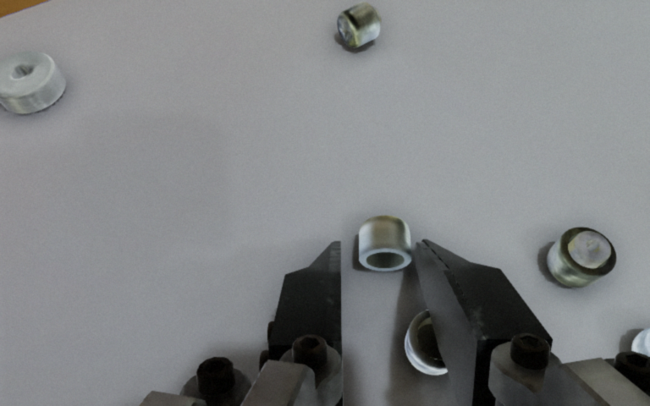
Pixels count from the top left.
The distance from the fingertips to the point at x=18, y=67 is 151 mm.
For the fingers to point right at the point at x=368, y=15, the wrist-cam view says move up.
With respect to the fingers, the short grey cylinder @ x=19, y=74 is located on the left.
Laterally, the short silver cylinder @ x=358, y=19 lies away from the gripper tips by 5 mm to the left.
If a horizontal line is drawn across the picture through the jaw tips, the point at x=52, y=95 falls above it.
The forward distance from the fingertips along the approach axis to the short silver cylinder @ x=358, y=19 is 61 mm.
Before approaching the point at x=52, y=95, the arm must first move 120 mm to the left and 41 mm up.
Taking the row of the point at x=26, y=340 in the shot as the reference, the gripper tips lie above it.
